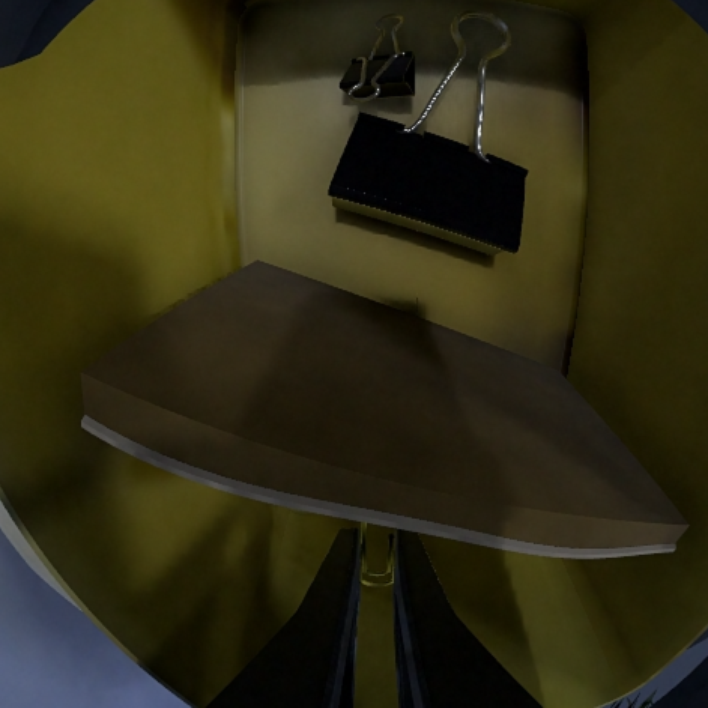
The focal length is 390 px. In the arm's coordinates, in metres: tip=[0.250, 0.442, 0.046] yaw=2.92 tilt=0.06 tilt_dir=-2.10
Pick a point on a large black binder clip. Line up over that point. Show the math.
Large black binder clip: pixel (466, 209)
Going straight down, the gripper lands at: (377, 434)
Offset right in the picture ≈ 0.021 m
Offset up in the picture ≈ 0.081 m
Picture right, in the arm's axes = (cos(yaw), sin(yaw)) = (cos(2.92), sin(2.92)) = (-0.976, 0.220)
Picture up, in the arm's axes = (-sin(yaw), cos(yaw)) = (-0.220, -0.976)
Move = offset right × picture right + offset up × picture up = 0.021 × (-0.976, 0.220) + 0.081 × (-0.220, -0.976) = (-0.038, -0.074) m
New position = tip + move = (0.250, 0.442) + (-0.038, -0.074) = (0.212, 0.368) m
Distance to move = √((-0.038)² + (-0.074)²) = 0.083 m
Lined up already (within 0.02 m)? 0.083 ≥ 0.02, so no
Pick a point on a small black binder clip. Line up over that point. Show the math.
Small black binder clip: pixel (393, 78)
Going straight down, the gripper lands at: (377, 434)
Offset right in the picture ≈ 0.000 m
Offset up in the picture ≈ 0.115 m
Picture right, in the arm's axes = (cos(yaw), sin(yaw)) = (cos(2.92), sin(2.92)) = (-0.976, 0.220)
Picture up, in the arm's axes = (-sin(yaw), cos(yaw)) = (-0.220, -0.976)
Move = offset right × picture right + offset up × picture up = 0.000 × (-0.976, 0.220) + 0.115 × (-0.220, -0.976) = (-0.025, -0.112) m
New position = tip + move = (0.250, 0.442) + (-0.025, -0.112) = (0.225, 0.330) m
Distance to move = √((-0.025)² + (-0.112)²) = 0.115 m
Lined up already (within 0.02 m)? 0.115 ≥ 0.02, so no
